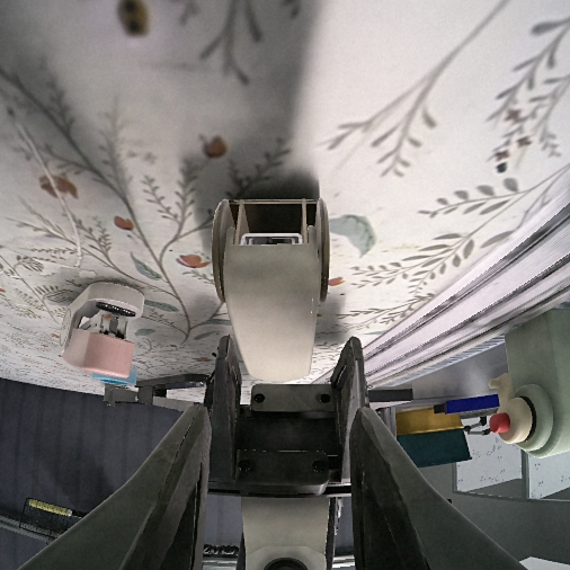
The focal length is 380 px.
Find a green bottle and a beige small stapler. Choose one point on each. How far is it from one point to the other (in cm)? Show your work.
Green bottle: at (539, 408), depth: about 16.8 cm
Beige small stapler: at (259, 299), depth: about 8.3 cm
Gap across the image: about 17.1 cm
Depth gap = 16.8 - 8.3 = 8.5 cm
Distance = sqrt(gap across the image^2 + depth gap^2) = sqrt(17.1^2 + 8.5^2) = 19.1 cm
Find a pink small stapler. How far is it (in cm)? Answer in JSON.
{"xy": [107, 345], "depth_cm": 13.9}
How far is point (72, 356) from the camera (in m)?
0.155
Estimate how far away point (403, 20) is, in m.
0.051
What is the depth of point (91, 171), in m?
0.089
